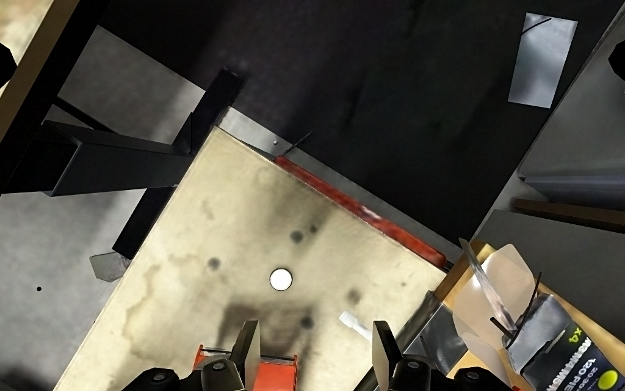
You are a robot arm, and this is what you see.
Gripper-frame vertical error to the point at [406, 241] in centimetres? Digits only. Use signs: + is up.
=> 2
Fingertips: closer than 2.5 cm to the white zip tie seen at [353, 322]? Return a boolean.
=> False
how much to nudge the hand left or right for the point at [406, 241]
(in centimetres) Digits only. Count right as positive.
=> 7
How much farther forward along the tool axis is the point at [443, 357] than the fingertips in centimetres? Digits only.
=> 5
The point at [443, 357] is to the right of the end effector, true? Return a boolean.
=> True
